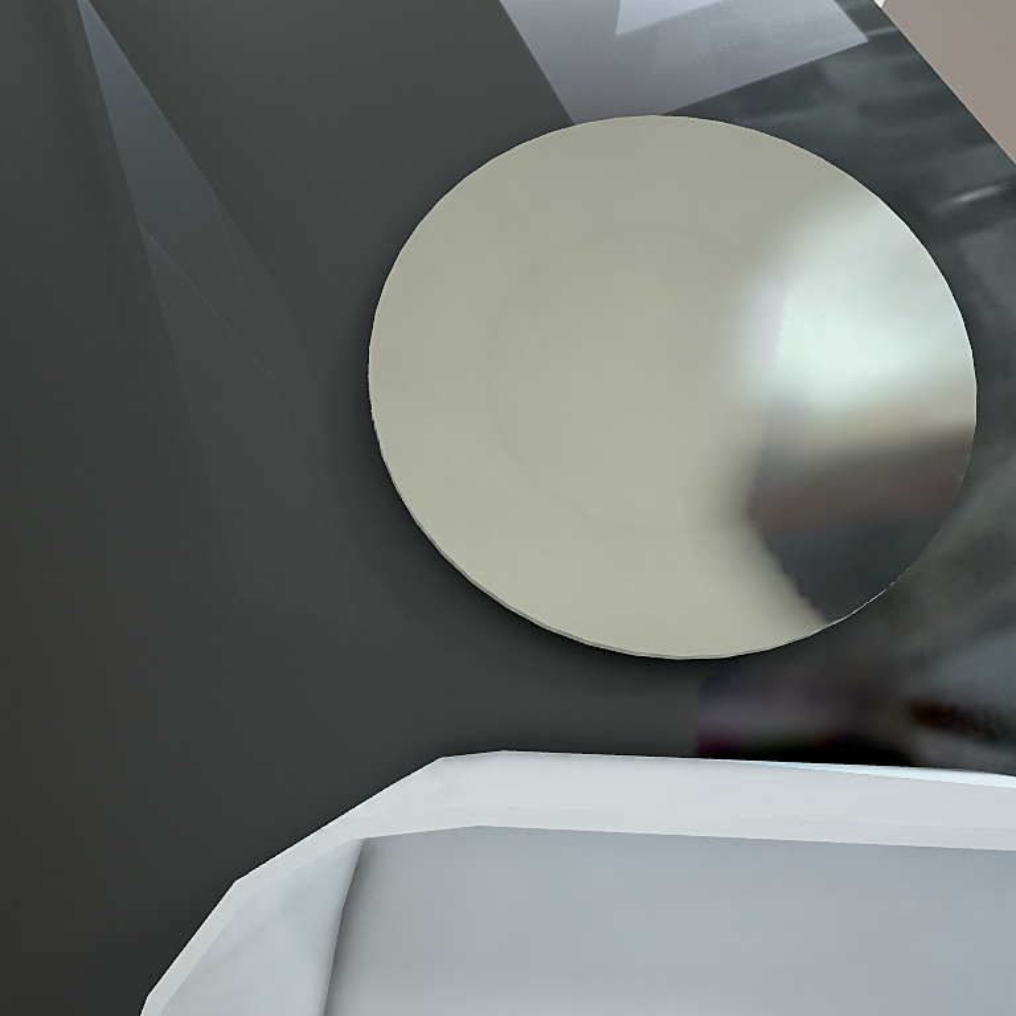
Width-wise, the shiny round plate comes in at 20.7cm.
